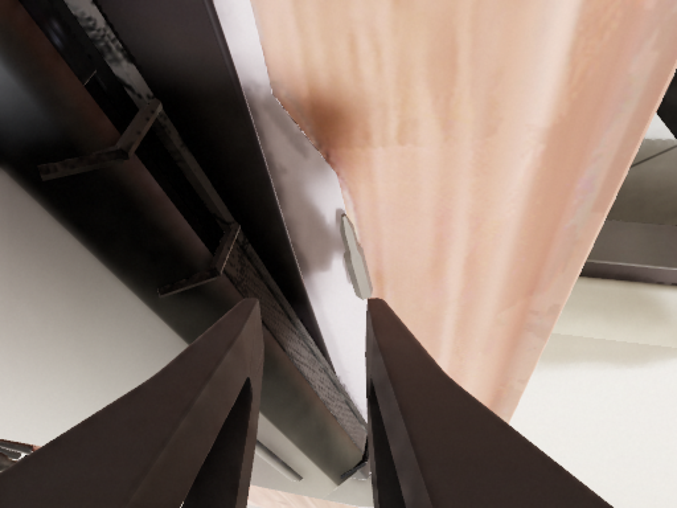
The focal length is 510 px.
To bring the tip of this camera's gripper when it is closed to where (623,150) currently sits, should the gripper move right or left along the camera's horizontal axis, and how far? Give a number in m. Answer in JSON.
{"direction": "right", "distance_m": 0.048}

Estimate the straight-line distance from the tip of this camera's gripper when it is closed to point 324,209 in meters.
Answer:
0.023

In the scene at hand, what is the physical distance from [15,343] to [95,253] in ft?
0.223

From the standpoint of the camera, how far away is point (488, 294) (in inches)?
4.54

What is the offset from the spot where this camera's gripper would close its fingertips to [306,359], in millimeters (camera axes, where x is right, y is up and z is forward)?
(-4, -15, 40)

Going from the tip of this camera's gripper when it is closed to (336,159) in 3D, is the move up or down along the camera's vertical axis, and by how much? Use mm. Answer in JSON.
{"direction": "up", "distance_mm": 31}

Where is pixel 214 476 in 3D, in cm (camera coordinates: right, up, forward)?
(-1.9, -3.5, 8.0)

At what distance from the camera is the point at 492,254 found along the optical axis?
103mm

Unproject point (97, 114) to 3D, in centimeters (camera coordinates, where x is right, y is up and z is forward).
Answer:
(-3.4, 2.0, 7.1)

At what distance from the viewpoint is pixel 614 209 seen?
1.180m

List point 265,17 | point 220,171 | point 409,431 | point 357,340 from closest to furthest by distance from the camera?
point 409,431
point 265,17
point 220,171
point 357,340

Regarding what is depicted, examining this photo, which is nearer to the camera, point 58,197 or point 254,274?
point 58,197

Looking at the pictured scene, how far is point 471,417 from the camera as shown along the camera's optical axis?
53 millimetres

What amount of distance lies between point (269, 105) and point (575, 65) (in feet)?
0.152

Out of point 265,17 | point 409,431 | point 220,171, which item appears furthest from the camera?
point 220,171

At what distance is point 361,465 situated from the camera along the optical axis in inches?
7.34

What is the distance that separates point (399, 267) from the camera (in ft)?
0.375

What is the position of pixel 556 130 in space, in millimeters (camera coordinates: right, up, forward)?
(33, 19, 76)

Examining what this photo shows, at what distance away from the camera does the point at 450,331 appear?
0.435 feet

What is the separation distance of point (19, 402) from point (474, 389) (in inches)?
6.44

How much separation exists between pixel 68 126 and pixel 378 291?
78mm

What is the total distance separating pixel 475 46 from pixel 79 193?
60mm

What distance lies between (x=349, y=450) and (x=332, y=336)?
5.2 centimetres

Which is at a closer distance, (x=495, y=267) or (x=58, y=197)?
(x=58, y=197)

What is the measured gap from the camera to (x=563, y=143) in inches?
3.07

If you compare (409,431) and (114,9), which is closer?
(409,431)

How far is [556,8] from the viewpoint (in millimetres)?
62
